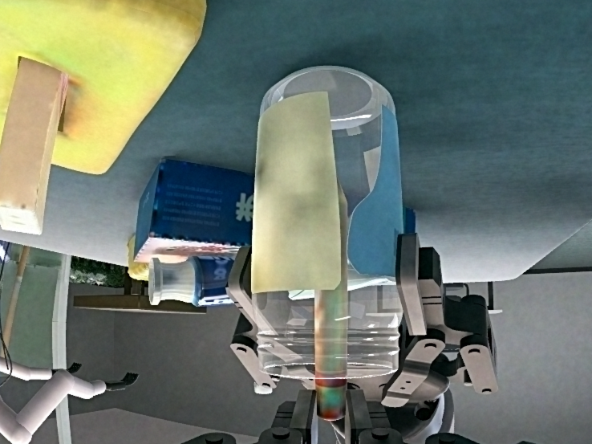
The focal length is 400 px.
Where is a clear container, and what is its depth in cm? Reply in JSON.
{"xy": [355, 194], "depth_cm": 12.6}
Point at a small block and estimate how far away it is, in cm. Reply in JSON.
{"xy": [17, 182], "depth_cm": 8.9}
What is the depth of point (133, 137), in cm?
19.1
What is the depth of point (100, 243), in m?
0.47
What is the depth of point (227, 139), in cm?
20.2
